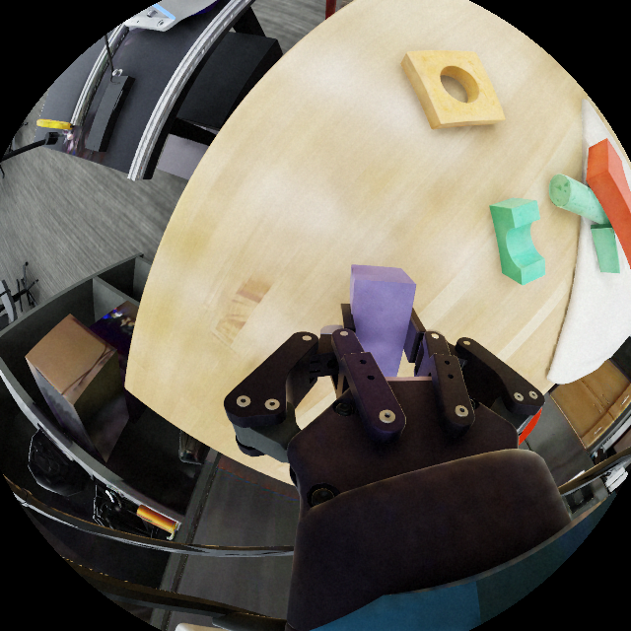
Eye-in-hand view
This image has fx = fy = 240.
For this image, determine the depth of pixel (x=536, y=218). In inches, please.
approximately 5.4in
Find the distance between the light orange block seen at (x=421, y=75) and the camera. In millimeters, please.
approximately 111mm
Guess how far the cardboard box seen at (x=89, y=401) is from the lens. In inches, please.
approximately 18.3in
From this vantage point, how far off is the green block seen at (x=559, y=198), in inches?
approximately 5.3in
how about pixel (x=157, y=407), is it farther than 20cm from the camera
yes
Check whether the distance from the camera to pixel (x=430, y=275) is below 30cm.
yes
